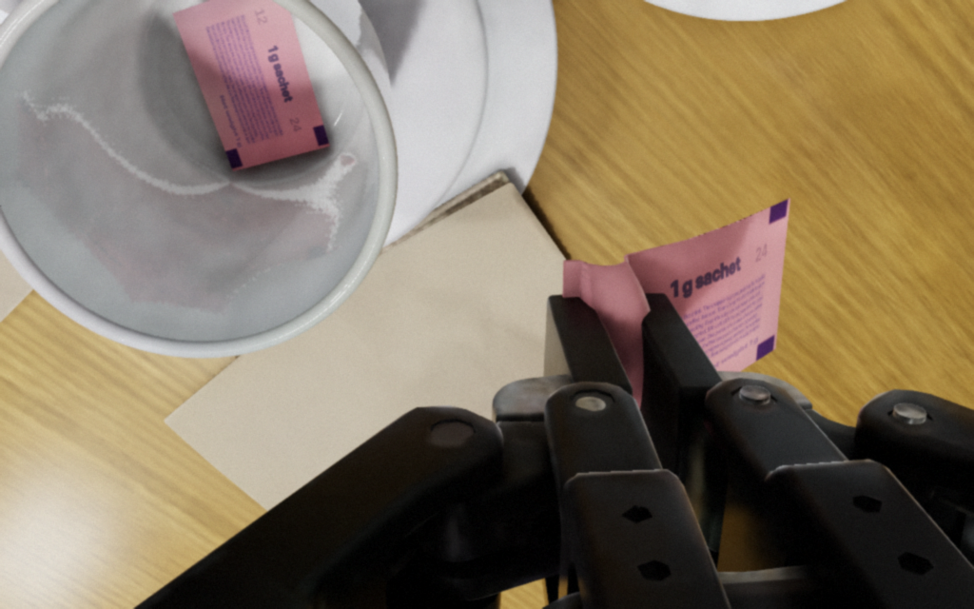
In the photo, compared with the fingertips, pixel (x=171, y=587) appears lower.
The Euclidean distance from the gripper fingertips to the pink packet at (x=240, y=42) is 19 centimeters.
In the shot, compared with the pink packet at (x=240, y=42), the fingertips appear lower.
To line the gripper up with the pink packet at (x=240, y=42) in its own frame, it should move 9 centimeters to the left and 3 centimeters up.
